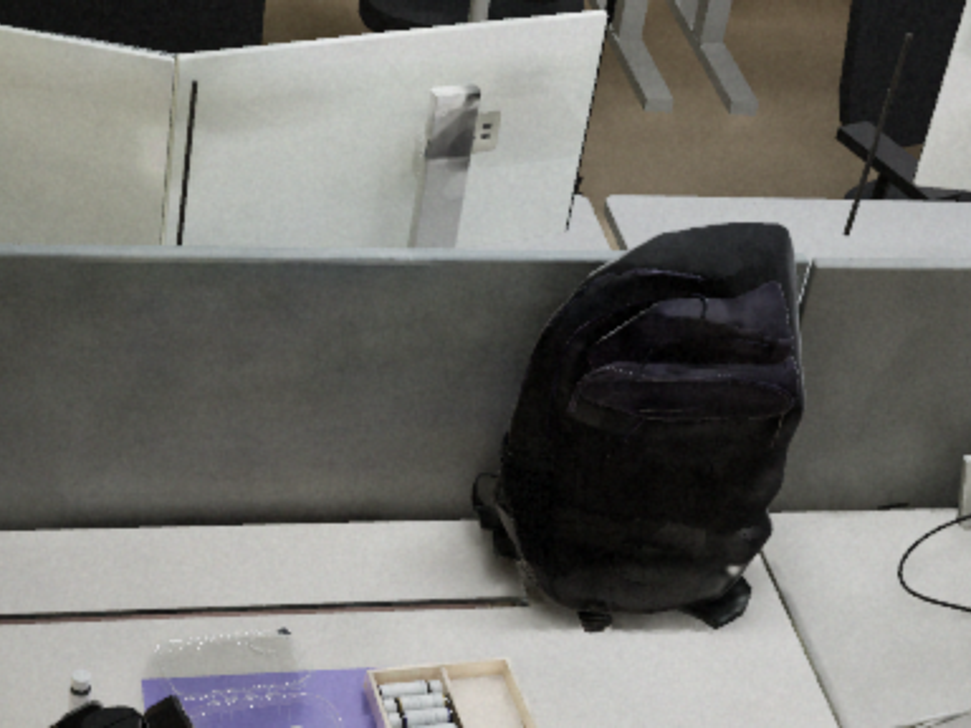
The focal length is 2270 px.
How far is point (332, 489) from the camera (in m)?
2.929
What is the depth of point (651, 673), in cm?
281.2
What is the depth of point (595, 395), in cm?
273.8
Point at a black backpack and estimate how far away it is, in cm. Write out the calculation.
Pixel: (615, 453)
Opposite edges: (582, 629), (717, 225)
Size in pixels = sqrt((717 - 582)**2 + (629 - 225)**2) = 426 px
Real size ~ 53.7 cm
Distance = focal length * real size / size in pixels = 2270 * 53.7 / 426 = 286.1 cm
